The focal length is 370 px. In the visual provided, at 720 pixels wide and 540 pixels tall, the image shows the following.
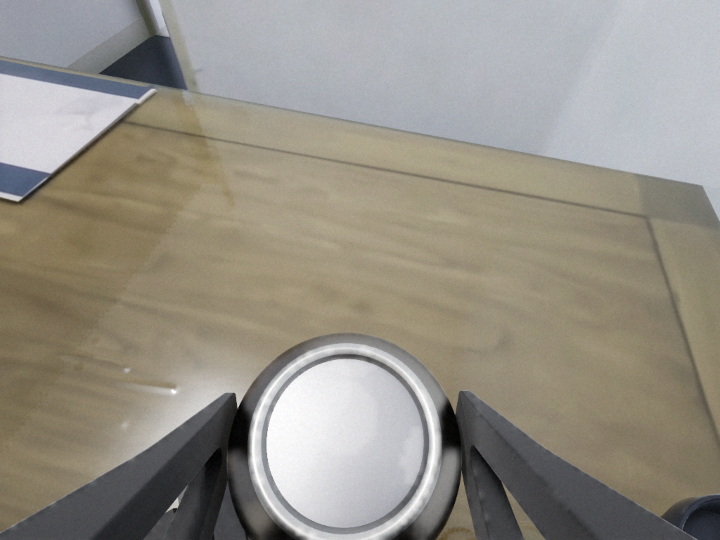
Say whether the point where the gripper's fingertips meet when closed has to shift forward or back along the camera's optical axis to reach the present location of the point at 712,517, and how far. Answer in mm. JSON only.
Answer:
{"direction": "forward", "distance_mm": 33}

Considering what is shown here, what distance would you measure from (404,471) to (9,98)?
2.800 feet

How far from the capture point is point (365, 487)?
8.8cm

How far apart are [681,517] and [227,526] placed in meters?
0.206

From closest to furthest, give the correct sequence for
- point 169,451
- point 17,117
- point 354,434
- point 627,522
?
point 627,522 → point 169,451 → point 354,434 → point 17,117

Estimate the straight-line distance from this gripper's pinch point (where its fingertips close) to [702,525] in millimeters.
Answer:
150

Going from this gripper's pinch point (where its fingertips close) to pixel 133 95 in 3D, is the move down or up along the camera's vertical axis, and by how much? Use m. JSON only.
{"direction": "up", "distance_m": 0.339}

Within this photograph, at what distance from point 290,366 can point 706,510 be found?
6.80 inches

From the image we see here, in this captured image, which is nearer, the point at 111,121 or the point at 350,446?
the point at 350,446

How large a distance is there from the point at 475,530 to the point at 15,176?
0.667 metres

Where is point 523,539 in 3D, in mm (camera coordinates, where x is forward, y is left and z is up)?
(85, -37, -62)

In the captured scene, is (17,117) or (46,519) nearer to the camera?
(46,519)

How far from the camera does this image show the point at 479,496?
0.298ft

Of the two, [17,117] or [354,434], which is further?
[17,117]

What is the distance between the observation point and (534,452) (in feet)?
0.238

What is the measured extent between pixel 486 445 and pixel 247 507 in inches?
2.28

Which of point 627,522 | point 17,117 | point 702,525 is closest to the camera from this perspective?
point 627,522

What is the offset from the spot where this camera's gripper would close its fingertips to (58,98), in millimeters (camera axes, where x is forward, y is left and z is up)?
(505, 498, 328)

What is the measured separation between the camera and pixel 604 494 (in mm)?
60

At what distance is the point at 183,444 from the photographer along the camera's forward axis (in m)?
0.077

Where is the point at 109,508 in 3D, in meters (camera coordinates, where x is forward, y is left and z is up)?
(0.057, 0.039, -0.037)

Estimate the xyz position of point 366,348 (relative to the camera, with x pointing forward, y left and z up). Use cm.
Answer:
(10.8, -0.2, -2.3)

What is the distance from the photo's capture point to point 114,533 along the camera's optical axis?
56 millimetres

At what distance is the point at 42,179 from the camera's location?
49.6 centimetres

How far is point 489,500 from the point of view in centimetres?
9.0

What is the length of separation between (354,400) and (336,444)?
12 mm

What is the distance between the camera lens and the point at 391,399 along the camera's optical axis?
10.1 cm
